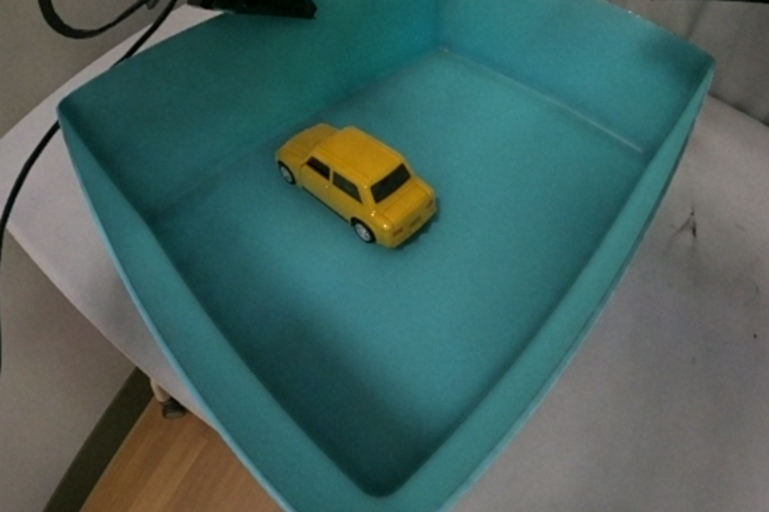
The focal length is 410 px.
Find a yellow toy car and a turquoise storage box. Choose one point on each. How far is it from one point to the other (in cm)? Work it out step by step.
Yellow toy car: at (372, 178), depth ≈ 21.2 cm
Turquoise storage box: at (428, 322), depth ≈ 20.3 cm
Difference in the image plane ≈ 7.9 cm
Depth difference = 21.2 - 20.3 = 0.9 cm
Total distance = sqrt(difference in the image plane^2 + depth difference^2) = sqrt(7.9^2 + 0.9^2) = 8.0 cm
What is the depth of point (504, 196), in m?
0.255
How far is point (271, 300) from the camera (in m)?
0.211
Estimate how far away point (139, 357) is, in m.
0.194
